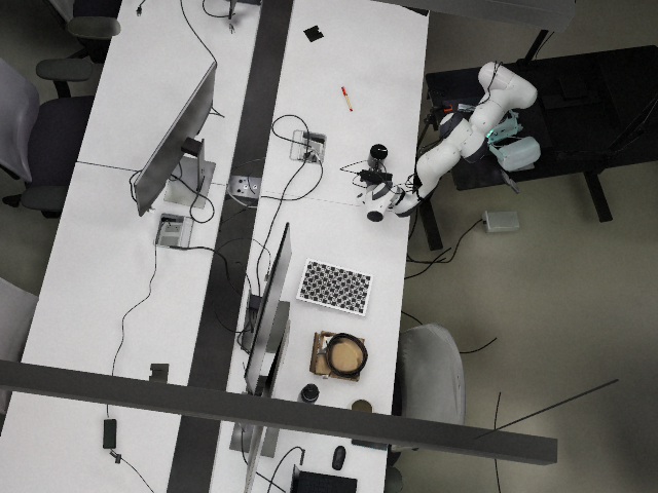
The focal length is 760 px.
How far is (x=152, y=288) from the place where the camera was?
3212 mm

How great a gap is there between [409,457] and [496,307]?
934 millimetres

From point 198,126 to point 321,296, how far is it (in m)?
0.880

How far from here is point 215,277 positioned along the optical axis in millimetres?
4017

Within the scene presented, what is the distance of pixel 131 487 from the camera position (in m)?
2.929

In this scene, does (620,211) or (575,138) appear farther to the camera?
(620,211)

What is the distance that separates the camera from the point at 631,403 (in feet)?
13.115

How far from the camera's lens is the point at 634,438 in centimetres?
393.4

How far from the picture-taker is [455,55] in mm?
4655

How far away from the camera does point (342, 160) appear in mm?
3506

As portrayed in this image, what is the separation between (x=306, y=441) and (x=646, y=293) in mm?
2249

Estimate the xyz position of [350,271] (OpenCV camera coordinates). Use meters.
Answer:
(0.092, 0.110, 3.315)

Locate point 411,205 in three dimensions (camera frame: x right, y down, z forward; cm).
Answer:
(34.6, -17.0, 318.7)

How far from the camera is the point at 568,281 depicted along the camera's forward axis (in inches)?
165.49

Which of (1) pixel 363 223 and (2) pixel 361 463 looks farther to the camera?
(1) pixel 363 223

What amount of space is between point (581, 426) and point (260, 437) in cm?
207.3

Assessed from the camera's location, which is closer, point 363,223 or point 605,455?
point 363,223
